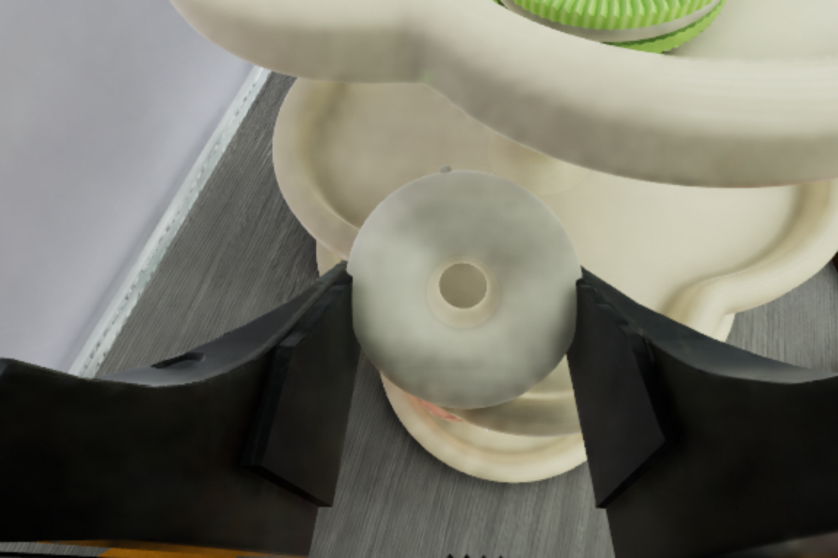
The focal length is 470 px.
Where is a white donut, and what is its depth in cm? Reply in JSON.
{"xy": [515, 350], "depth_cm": 12.4}
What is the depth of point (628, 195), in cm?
20.2
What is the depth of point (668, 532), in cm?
8.1
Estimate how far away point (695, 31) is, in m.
0.078
